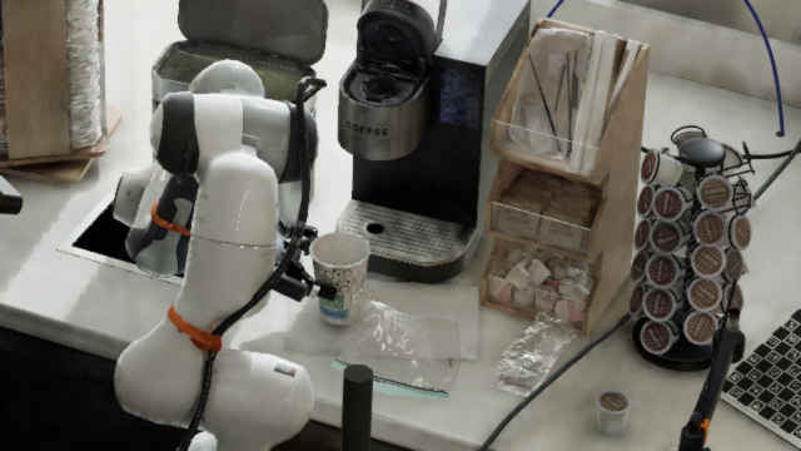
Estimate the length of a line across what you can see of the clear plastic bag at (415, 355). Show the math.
Physical size ~ 15.6 cm
Edges: (354, 332), (457, 371)
Apparent size = sqrt((457 - 354)**2 + (371 - 332)**2) = 110 px
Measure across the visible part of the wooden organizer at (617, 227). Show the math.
Physical size ~ 21.3 cm
Edges: (498, 170), (638, 182)
Apparent size = sqrt((638 - 498)**2 + (182 - 170)**2) = 141 px
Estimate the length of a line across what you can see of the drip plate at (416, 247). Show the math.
Physical size ~ 20.2 cm
Edges: (336, 221), (465, 250)
Apparent size = sqrt((465 - 336)**2 + (250 - 221)**2) = 132 px
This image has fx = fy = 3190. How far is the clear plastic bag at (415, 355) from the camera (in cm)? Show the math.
Distance = focal length * physical size / apparent size = 3190 * 15.6 / 110 = 452.4 cm
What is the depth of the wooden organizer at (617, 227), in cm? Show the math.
Distance = focal length * physical size / apparent size = 3190 * 21.3 / 141 = 481.9 cm
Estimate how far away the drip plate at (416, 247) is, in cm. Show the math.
Distance = focal length * physical size / apparent size = 3190 * 20.2 / 132 = 488.2 cm
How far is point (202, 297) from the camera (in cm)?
401.0
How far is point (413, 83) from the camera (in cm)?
464.1
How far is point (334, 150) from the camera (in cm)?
500.9
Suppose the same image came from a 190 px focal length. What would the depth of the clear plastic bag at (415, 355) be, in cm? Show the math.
Distance = focal length * physical size / apparent size = 190 * 15.6 / 110 = 26.9 cm
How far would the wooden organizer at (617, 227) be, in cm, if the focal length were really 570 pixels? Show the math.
Distance = focal length * physical size / apparent size = 570 * 21.3 / 141 = 86.1 cm
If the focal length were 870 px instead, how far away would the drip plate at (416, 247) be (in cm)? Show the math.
Distance = focal length * physical size / apparent size = 870 * 20.2 / 132 = 133.1 cm
